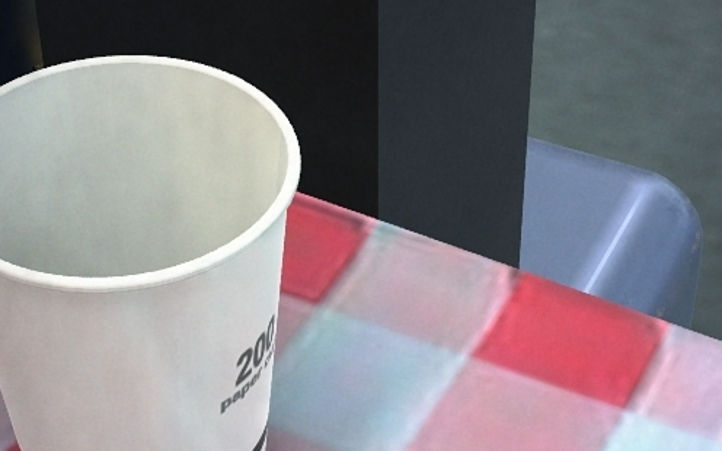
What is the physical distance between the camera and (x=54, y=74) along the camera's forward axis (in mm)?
402

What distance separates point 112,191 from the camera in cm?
42.2

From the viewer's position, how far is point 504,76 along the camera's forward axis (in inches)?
29.97

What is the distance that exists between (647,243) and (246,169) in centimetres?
79.3

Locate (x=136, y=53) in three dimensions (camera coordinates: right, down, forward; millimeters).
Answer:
(-81, -62, 689)

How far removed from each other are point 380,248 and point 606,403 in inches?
3.02

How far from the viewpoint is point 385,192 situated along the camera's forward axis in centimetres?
67.9

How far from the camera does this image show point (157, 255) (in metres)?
0.433

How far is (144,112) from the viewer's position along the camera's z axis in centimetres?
41.2

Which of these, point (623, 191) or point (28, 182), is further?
point (623, 191)

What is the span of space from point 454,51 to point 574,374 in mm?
266

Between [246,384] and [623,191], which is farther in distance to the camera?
[623,191]

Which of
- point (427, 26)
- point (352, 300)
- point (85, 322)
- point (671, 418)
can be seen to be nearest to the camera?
point (85, 322)

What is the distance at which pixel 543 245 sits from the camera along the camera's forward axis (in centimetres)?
116.3

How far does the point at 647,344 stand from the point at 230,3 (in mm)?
245

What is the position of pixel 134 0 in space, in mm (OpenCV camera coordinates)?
(-79, -79, 674)

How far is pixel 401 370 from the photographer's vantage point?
0.456 m

